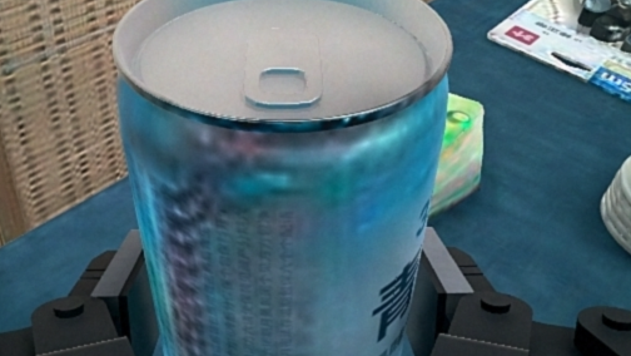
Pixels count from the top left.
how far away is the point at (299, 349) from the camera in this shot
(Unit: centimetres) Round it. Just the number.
11
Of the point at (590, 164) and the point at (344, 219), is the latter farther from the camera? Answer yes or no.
no
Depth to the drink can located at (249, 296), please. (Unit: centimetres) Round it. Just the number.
10
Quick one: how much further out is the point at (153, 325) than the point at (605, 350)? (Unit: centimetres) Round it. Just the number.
4
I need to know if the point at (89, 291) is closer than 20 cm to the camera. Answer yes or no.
yes
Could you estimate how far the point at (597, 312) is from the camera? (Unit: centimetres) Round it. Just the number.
11
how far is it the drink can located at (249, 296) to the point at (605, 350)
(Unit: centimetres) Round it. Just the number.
5
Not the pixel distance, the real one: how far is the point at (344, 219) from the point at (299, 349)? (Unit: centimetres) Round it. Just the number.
3
